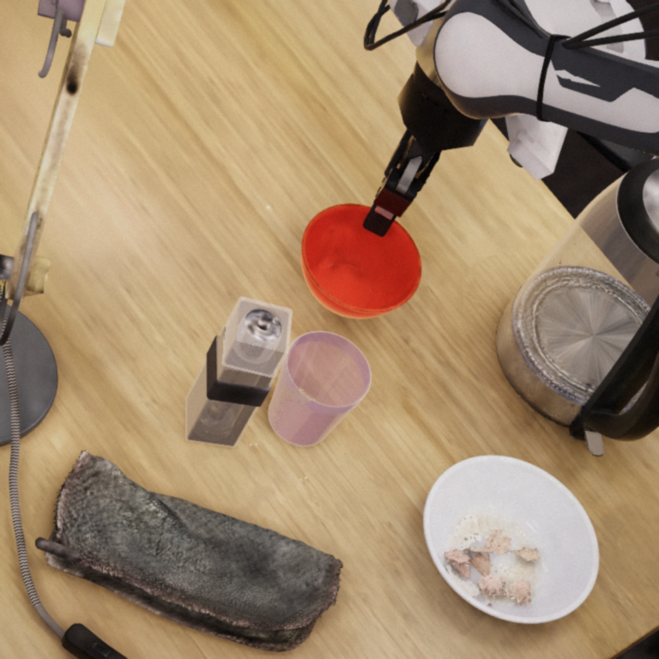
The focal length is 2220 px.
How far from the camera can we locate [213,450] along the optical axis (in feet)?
6.101

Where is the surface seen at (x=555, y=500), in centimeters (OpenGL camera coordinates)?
(19.3, -14.6, -189.8)

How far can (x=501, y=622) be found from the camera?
1.857m

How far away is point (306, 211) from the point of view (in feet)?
6.690

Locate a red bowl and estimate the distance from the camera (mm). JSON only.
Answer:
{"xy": [366, 283], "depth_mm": 1969}

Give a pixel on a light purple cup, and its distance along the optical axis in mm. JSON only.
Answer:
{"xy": [337, 357], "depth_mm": 1880}

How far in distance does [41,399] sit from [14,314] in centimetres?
25.8

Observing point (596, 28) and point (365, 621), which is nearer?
point (596, 28)

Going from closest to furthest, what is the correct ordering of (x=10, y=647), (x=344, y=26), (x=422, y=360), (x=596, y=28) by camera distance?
(x=596, y=28) → (x=10, y=647) → (x=422, y=360) → (x=344, y=26)

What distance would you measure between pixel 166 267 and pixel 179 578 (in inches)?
12.49

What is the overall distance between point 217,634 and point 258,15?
67.8cm

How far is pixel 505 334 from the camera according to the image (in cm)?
200.3

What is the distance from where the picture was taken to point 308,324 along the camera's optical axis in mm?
1966

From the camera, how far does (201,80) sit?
208.7 cm

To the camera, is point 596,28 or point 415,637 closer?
point 596,28

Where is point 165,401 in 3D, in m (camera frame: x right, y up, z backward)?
(-0.138, -0.060, -1.871)

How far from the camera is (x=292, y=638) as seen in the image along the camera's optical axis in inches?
69.96

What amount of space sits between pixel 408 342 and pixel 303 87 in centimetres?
29.2

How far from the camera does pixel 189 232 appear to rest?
77.96 inches

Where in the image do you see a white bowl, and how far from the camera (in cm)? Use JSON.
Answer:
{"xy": [471, 492], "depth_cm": 189.4}
